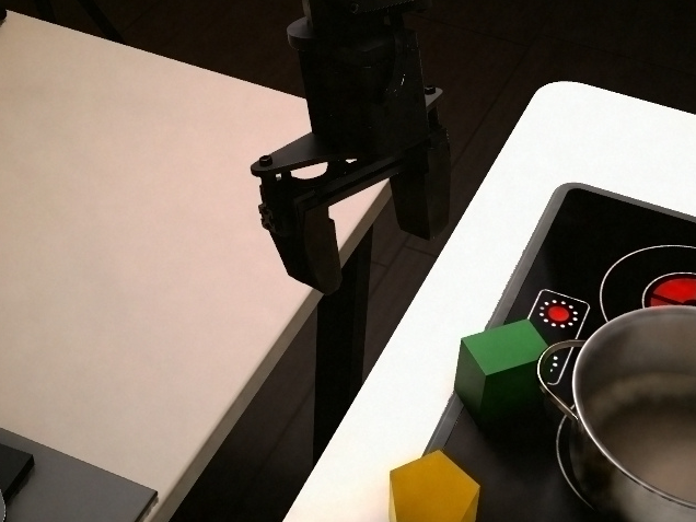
(1) In terms of distance from the camera, does the yellow block located at (442, 488) exceed the point at (164, 420)?
A: No
B: Yes
Solution: A: No
(2) Along the viewing direction, how far away is the green block located at (500, 370)?
A: 53.9cm
B: 77.9cm
Solution: A: 53.9cm
(3) distance camera the point at (422, 470)
A: 33.4cm
B: 49.2cm
Solution: B: 49.2cm
(4) Camera-to-point at (663, 300) range?
A: 31.9cm
B: 63.3cm
Solution: B: 63.3cm
(5) In terms of depth, which comes first from the camera: the point at (540, 57) or the point at (386, 35)?
A: the point at (386, 35)
B: the point at (540, 57)
Solution: A: the point at (386, 35)
(6) Guess how far the point at (242, 361) is from the lens.
A: 76.2cm
B: 152.7cm
C: 305.9cm
Solution: A: 76.2cm
(7) Q: distance between the point at (164, 420) and the yellow block located at (442, 488)?
A: 28.3cm
B: 97.6cm
C: 52.6cm
Solution: A: 28.3cm
(8) What distance separates the point at (303, 228) from the camera?
A: 46.3cm
B: 31.2cm
Solution: A: 46.3cm
